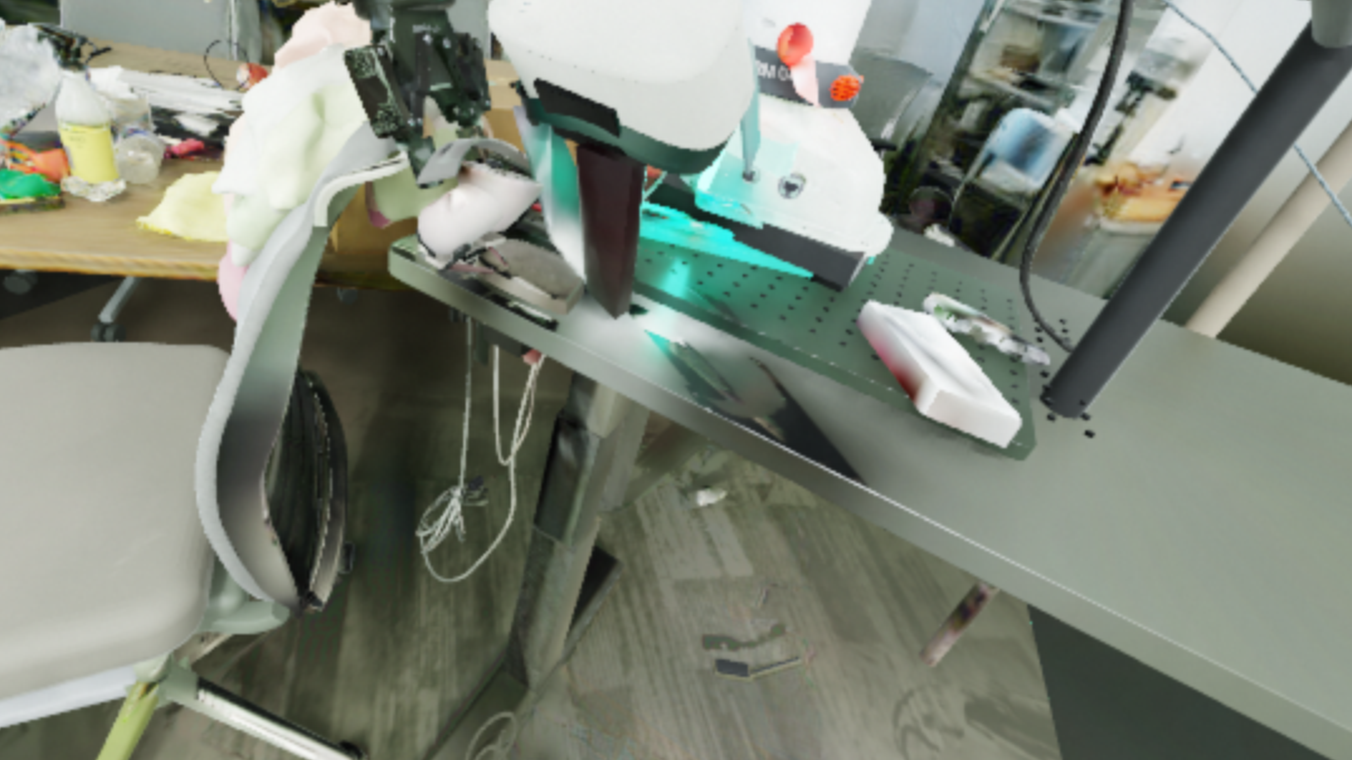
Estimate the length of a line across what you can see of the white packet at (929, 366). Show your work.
Physical span ≈ 13.9 cm
Opposite edges: (875, 302), (994, 442)
Span in the image = √((994 - 875)² + (442 - 302)²) = 184 px
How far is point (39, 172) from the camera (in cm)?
94.6
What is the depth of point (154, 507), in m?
0.70
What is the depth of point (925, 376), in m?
0.42
